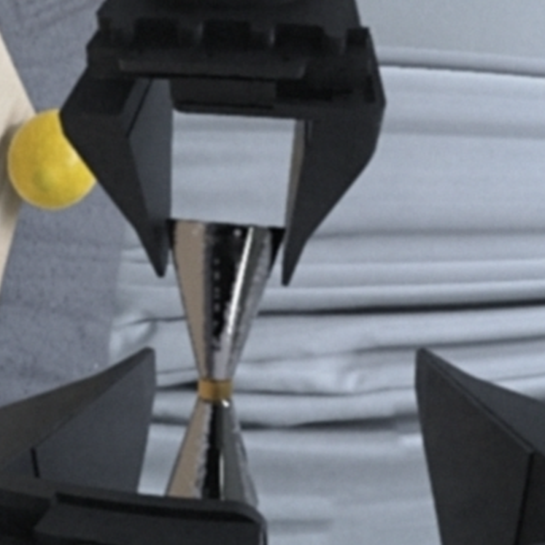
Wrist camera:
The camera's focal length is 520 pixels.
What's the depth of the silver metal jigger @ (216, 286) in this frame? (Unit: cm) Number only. 17.9
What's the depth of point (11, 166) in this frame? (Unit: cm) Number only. 30.4
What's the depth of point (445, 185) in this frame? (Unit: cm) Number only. 74.6
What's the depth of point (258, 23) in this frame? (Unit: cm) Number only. 13.0
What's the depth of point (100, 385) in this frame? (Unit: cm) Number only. 11.2
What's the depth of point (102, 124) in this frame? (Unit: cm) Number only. 14.3
